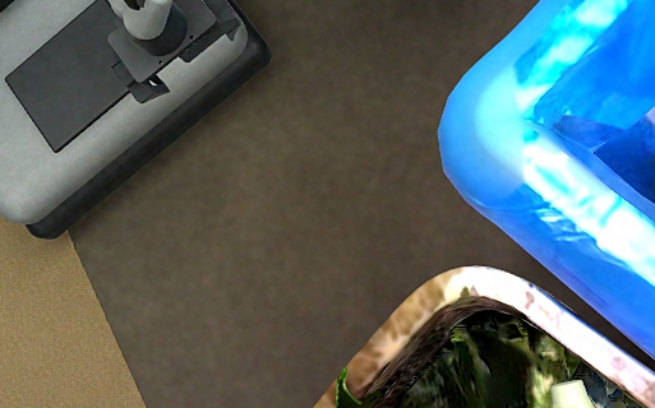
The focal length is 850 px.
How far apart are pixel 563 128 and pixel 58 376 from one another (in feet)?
3.415

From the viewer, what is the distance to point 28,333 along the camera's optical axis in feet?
4.686

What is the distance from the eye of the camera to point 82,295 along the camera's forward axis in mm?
1417

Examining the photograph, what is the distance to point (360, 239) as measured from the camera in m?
1.335

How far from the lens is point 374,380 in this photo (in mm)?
711

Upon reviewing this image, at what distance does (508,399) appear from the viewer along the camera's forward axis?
0.721 metres

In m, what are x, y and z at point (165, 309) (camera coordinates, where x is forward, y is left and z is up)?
(1.389, 0.266, -0.174)

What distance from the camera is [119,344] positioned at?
55.03 inches

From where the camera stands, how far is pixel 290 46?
1404mm

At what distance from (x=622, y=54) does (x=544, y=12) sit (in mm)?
69

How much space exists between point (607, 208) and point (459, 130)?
0.123 meters

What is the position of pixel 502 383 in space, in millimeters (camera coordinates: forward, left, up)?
(736, -154, -158)

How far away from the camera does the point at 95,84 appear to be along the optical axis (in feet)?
4.112

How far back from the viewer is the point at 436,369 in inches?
31.80

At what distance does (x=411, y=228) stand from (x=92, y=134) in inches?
19.81

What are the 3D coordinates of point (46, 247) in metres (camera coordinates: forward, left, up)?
(1.443, 0.478, -0.076)
